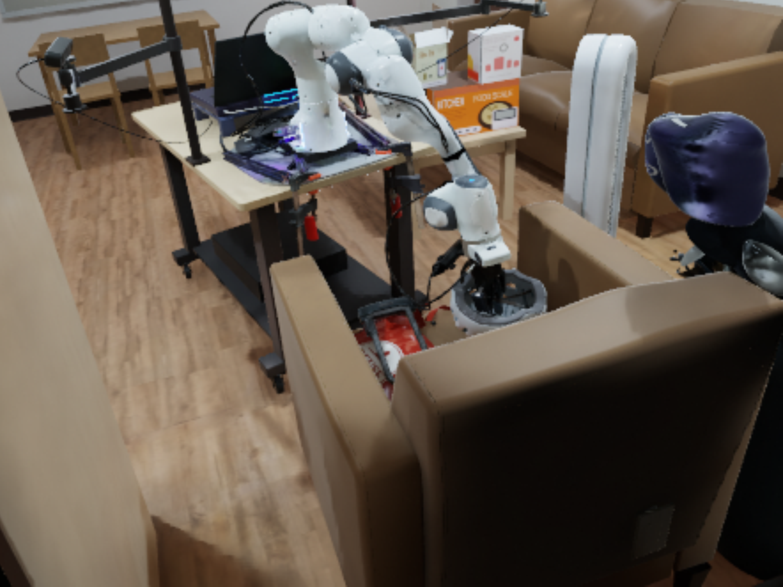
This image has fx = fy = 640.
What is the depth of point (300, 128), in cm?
184.5
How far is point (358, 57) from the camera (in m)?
1.451
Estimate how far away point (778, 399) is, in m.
1.149
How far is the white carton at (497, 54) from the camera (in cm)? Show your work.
Physical size ≈ 23.0 cm
Edges: (467, 54), (522, 54)
Size in pixels = 522 - 467 = 55 px
Depth = focal length * physical size / size in pixels = 640 * 23.0 / 55 = 267.6 cm
